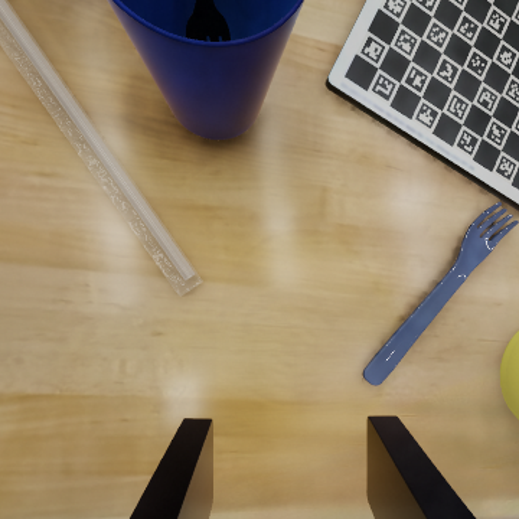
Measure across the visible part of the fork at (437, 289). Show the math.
Physical size ~ 17.4 cm
Edge pixels: (363, 377), (506, 209)
Size in the image = sqrt((506 - 363)**2 + (377 - 209)**2) = 221 px
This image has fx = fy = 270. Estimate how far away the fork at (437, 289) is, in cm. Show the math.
Depth = focal length * physical size / size in the image = 270 * 17.4 / 221 = 21.3 cm
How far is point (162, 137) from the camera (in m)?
0.182
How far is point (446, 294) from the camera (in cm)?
20.8
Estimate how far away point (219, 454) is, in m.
0.188
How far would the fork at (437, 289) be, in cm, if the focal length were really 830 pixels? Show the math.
Depth = focal length * physical size / size in the image = 830 * 17.4 / 221 = 65.3 cm
